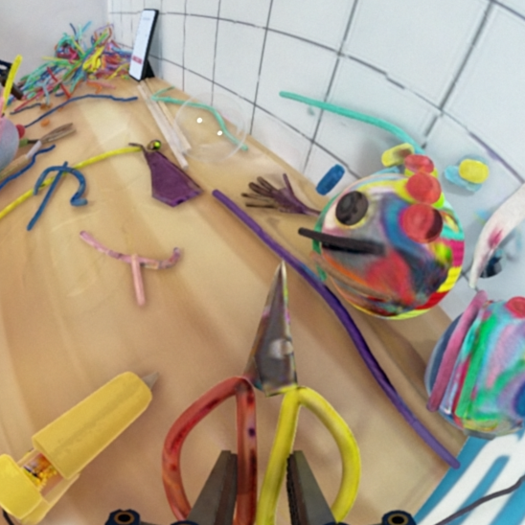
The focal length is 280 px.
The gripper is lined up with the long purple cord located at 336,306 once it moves 5.7 cm right and 8.0 cm up.
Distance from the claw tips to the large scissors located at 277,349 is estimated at 6.4 cm.
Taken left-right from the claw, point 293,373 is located 1.6 cm right.
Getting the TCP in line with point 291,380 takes 1.5 cm right and 4.2 cm up.
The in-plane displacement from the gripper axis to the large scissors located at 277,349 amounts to 0.8 cm right and 5.7 cm up.
